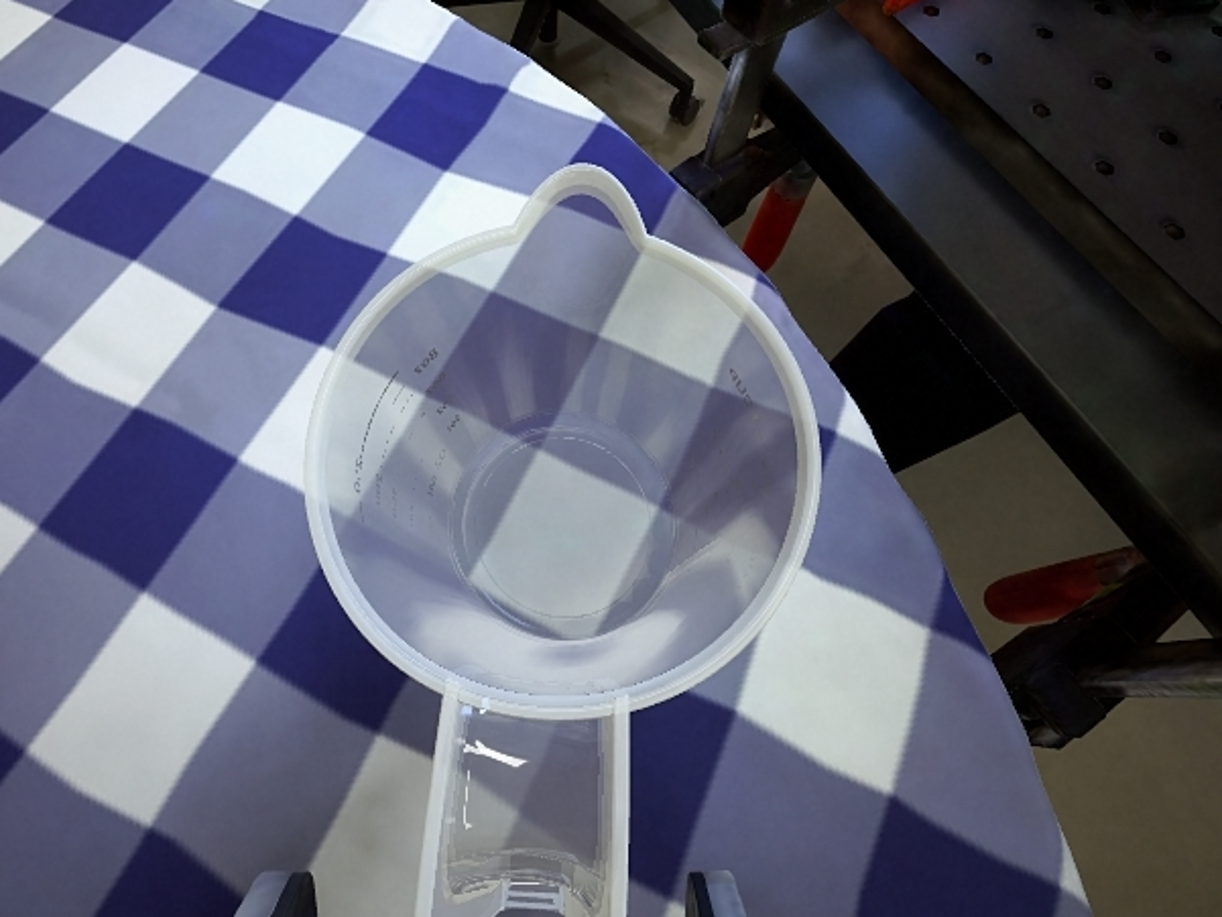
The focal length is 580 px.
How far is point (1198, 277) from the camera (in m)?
0.16
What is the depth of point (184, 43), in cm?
25.1
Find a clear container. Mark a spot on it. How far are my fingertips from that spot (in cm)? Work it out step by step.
Where the fingertips would meet: pixel (501, 888), depth ≈ 9.0 cm
Clear container: pixel (625, 466), depth ≈ 17.7 cm
Ahead = object depth - fingertip depth = 17.7 - 9.0 = 8.7 cm
Right of the fingertips ≈ 2.9 cm
Down from the fingertips ≈ -5.5 cm
Straight-line distance = √(ahead² + right² + down²) = √(8.7² + 2.9² + (-5.5)²) = 10.7 cm
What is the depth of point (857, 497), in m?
0.18
